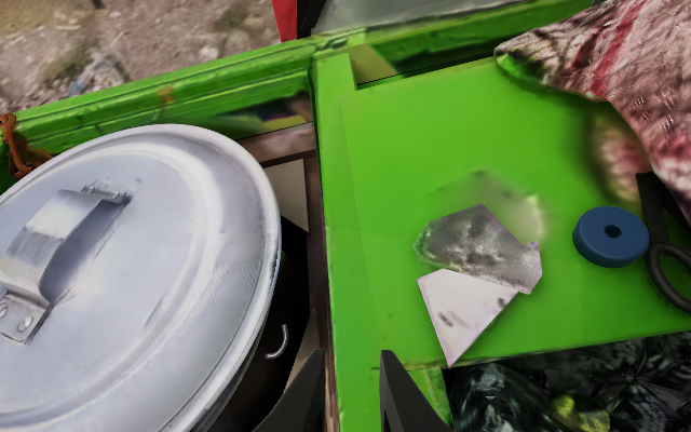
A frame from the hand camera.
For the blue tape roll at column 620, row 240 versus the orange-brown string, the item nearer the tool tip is the blue tape roll.
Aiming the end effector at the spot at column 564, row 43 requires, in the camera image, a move up.
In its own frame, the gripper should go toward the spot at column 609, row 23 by 156 millimeters to the right and 97 millimeters up.
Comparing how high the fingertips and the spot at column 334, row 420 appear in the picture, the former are higher.
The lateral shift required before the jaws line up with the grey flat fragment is 64 millimeters to the right.
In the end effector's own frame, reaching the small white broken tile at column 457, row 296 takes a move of 55 millimeters to the right, 36 millimeters down and 85 millimeters forward.
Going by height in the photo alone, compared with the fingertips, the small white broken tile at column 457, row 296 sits higher.
